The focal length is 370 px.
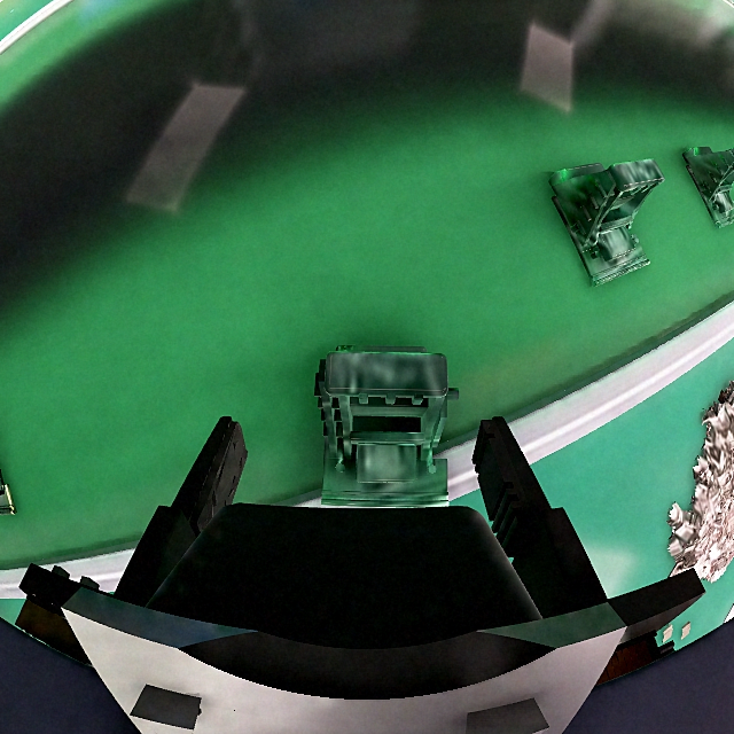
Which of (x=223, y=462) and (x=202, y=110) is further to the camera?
(x=202, y=110)

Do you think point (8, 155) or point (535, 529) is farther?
point (8, 155)

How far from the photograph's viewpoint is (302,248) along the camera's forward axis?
7.21 inches

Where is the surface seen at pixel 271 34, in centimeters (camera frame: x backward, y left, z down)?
(-19.1, 7.2, -24.9)

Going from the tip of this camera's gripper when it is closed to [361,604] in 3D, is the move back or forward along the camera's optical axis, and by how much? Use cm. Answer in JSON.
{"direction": "back", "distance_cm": 8.9}

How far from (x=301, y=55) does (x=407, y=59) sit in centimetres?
7.4

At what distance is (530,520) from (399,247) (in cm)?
15.0

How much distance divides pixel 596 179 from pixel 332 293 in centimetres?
15.3

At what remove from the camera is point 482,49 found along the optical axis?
0.195 meters

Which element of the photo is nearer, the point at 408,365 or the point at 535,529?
the point at 535,529

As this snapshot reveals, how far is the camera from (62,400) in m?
0.174

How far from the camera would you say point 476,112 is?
7.53 inches

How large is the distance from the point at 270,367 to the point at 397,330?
0.217ft

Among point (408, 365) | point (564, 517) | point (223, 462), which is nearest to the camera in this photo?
point (564, 517)

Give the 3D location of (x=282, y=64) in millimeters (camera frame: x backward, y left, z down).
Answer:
(-189, 58, -207)

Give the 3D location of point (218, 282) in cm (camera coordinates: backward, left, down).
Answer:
(-18.1, 7.8, -4.5)

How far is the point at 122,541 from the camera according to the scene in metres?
0.171

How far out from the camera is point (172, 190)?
0.598ft

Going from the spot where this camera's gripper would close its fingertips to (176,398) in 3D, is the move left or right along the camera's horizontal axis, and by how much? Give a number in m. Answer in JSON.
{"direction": "left", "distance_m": 0.099}

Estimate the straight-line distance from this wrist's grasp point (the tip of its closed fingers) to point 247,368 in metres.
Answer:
0.096

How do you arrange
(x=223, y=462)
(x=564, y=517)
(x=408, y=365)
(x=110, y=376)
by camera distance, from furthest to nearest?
(x=110, y=376)
(x=408, y=365)
(x=223, y=462)
(x=564, y=517)

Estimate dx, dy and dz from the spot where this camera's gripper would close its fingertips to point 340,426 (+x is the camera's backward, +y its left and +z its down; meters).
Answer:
(-0.051, 0.010, 0.004)

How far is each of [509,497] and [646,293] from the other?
0.664 ft

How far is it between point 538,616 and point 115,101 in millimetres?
343

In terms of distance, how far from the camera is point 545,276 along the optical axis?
0.187 meters

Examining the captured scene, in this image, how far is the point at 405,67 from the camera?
192mm

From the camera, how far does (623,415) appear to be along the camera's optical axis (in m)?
0.185
